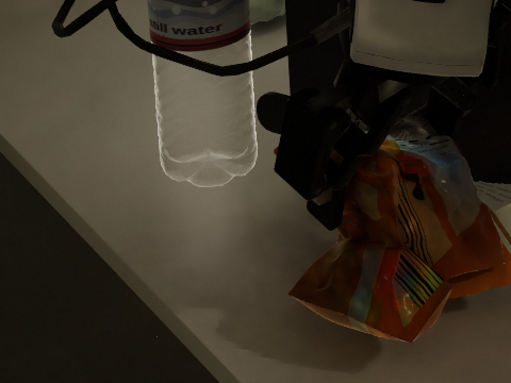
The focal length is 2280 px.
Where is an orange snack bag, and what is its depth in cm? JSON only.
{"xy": [457, 242], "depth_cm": 125.1}
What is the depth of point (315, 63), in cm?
136.6
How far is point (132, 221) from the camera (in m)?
1.405
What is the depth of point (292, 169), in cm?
118.5
